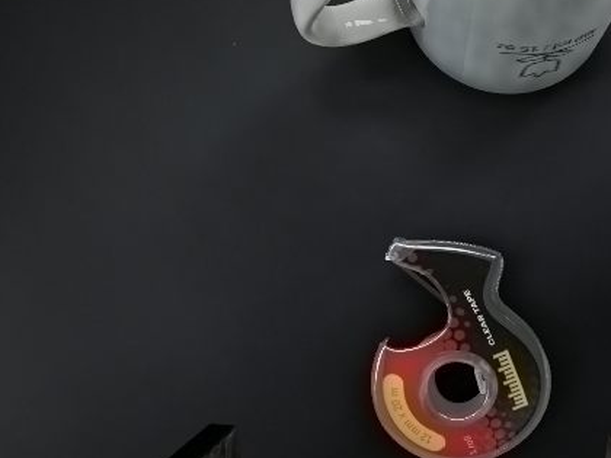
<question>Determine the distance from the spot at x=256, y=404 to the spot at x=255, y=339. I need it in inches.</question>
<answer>The distance is about 1.1 inches.</answer>
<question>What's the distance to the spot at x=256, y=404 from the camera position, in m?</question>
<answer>Close to 0.242 meters.</answer>
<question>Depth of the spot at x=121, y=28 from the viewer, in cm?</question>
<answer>Somewhere near 25.7 centimeters.</answer>
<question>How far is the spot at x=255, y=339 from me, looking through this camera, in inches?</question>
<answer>That's 9.5 inches.</answer>
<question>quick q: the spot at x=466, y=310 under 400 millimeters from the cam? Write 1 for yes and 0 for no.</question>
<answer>1</answer>
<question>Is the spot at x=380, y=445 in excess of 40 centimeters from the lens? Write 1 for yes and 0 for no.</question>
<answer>0</answer>
